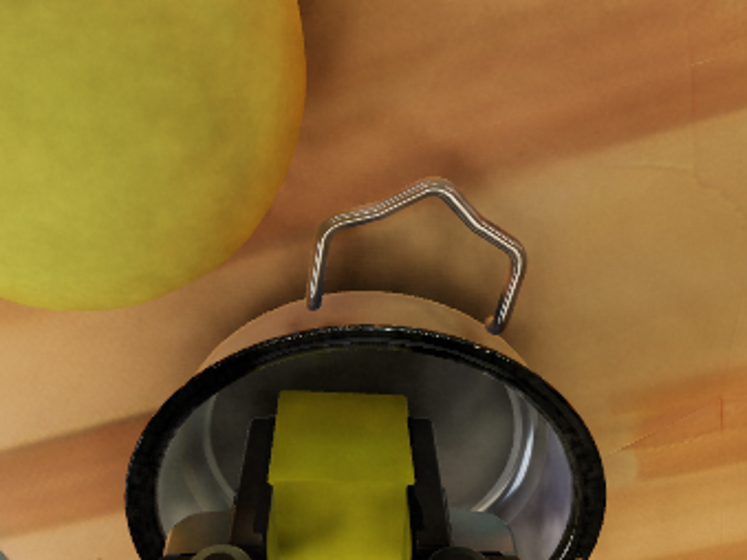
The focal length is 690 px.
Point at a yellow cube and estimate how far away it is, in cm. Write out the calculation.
Pixel: (344, 439)
Edge pixels: (269, 482), (405, 487)
Size in the image = √((405 - 269)² + (487 - 482)²) = 136 px
True size ≈ 2.7 cm
Distance from the camera = focal length × true size / size in the image = 690 × 2.7 / 136 = 13.7 cm
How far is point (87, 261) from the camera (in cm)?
8.4
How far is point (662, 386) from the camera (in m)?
0.16
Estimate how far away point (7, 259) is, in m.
0.08
